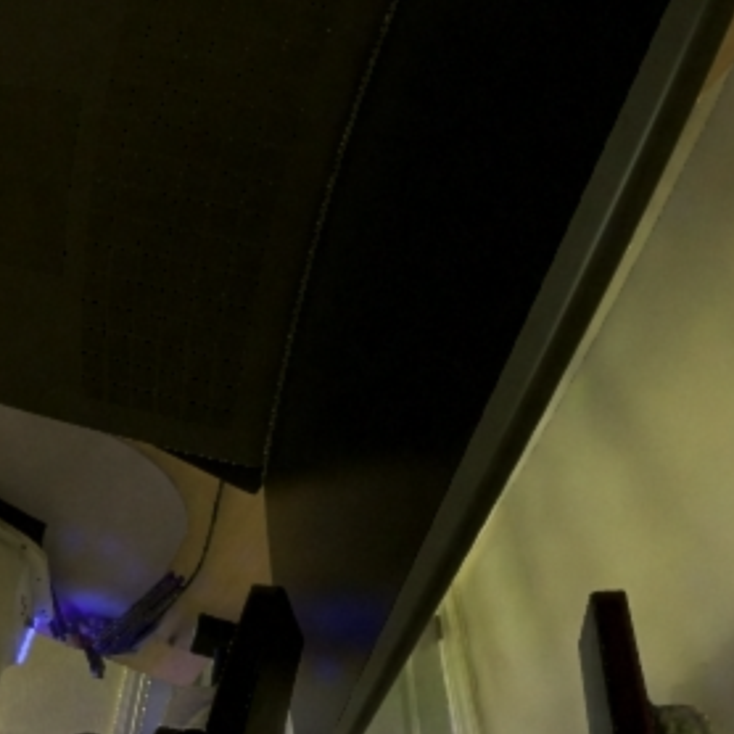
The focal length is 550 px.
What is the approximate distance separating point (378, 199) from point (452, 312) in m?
0.084

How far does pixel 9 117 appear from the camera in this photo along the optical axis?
10.10 inches

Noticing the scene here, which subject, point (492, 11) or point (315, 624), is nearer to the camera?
point (492, 11)

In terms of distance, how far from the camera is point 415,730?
4.036 ft

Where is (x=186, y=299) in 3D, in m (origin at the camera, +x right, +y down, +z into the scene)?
(-0.108, -0.040, 0.317)

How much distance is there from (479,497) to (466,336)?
30 mm

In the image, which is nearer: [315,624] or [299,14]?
[315,624]

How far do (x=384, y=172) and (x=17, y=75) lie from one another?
9.56 inches

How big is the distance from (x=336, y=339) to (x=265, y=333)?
136mm

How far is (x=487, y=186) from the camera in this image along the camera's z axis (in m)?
0.102

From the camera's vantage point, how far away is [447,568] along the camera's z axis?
0.329 feet

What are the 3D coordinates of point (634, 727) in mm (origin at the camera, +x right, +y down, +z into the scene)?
(42, 61, 70)

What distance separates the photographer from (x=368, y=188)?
19.5 cm

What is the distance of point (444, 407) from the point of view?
106 mm

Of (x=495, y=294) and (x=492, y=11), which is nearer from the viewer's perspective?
(x=495, y=294)

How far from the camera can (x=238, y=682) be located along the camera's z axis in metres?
0.090

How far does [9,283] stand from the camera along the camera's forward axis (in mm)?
309
